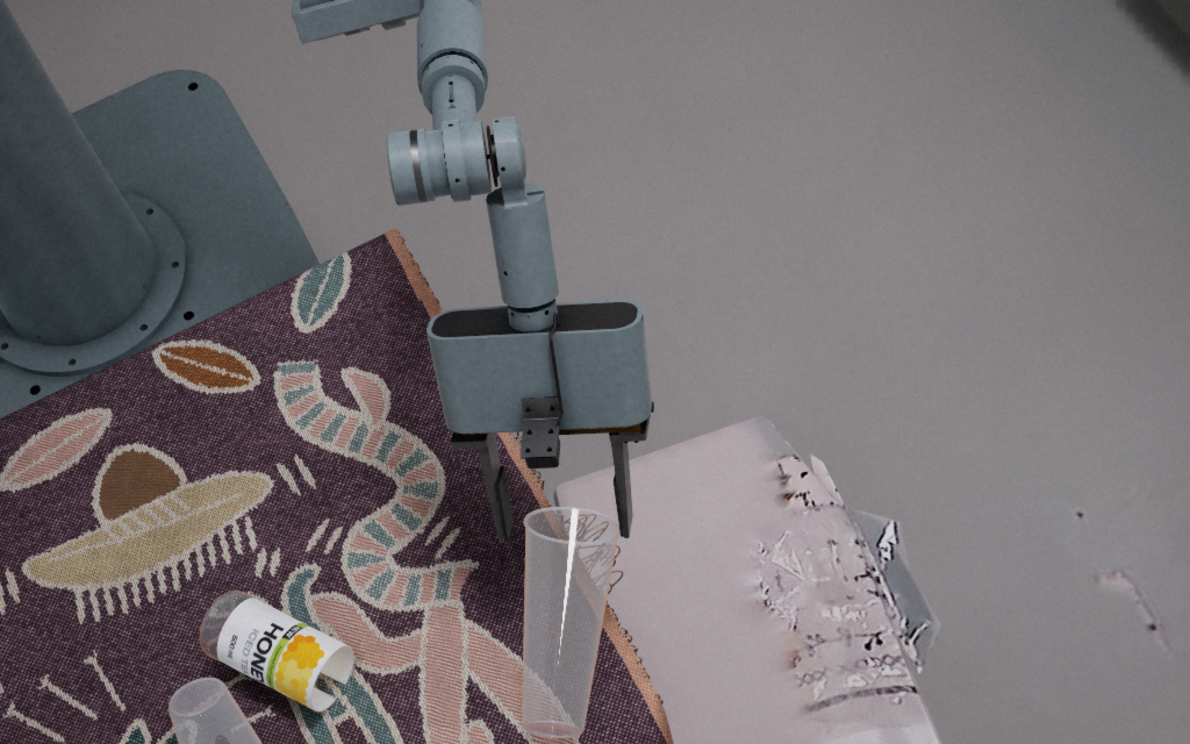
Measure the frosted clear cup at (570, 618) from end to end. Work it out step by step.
True size ≈ 18.1 cm
Edge pixels: (570, 738), (571, 507)
Apparent size = sqrt((571 - 570)^2 + (738 - 507)^2) = 231 px
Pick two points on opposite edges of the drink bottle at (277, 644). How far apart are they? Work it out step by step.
True size ≈ 5.8 cm
Edge pixels: (259, 682), (292, 617)
Apparent size = sqrt((292 - 259)^2 + (682 - 617)^2) = 73 px
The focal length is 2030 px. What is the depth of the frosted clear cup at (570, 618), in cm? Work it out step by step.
Distance = focal length * true size / apparent size = 2030 * 18.1 / 231 = 159.1 cm
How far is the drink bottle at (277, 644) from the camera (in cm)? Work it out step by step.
Distance = focal length * true size / apparent size = 2030 * 5.8 / 73 = 161.3 cm
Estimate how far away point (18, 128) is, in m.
2.00
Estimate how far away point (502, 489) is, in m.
1.56
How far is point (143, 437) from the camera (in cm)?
179.7
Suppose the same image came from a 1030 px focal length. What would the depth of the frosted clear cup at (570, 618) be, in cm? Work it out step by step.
Distance = focal length * true size / apparent size = 1030 * 18.1 / 231 = 80.7 cm
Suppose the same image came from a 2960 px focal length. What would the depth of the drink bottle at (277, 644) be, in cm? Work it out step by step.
Distance = focal length * true size / apparent size = 2960 * 5.8 / 73 = 235.2 cm
